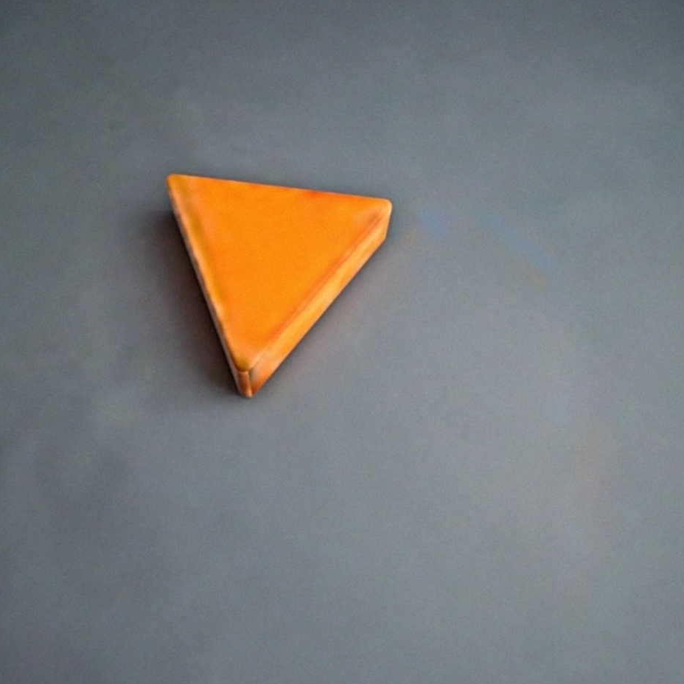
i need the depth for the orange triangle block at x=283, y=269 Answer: approximately 13.7 cm
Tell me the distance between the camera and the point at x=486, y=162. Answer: approximately 17.9 cm
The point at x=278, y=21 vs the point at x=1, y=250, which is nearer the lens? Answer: the point at x=1, y=250
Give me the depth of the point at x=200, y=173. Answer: approximately 16.8 cm
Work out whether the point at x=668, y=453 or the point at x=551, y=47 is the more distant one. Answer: the point at x=551, y=47
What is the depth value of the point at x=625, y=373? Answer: approximately 14.5 cm
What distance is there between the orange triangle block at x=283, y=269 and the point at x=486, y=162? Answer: approximately 8.1 cm
